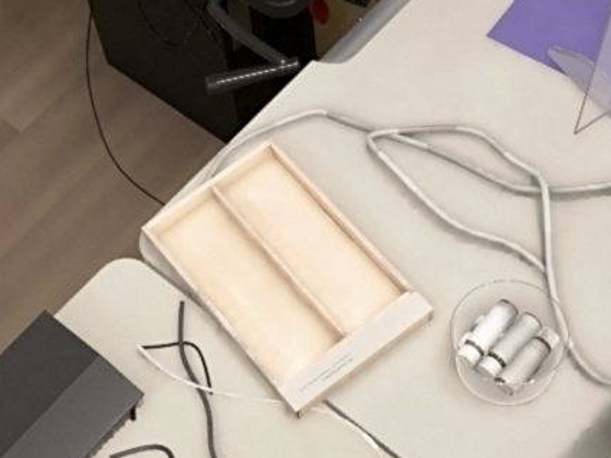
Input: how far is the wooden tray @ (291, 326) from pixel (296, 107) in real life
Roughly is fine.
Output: 0.3 meters
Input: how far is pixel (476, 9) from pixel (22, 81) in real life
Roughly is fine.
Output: 1.2 meters
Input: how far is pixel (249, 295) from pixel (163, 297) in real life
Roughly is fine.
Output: 0.1 meters
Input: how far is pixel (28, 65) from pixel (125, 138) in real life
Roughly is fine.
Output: 0.3 meters
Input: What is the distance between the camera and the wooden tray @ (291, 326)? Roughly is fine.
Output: 1.5 meters
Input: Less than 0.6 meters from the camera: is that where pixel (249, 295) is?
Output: No
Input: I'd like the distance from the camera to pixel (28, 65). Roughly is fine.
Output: 2.6 meters
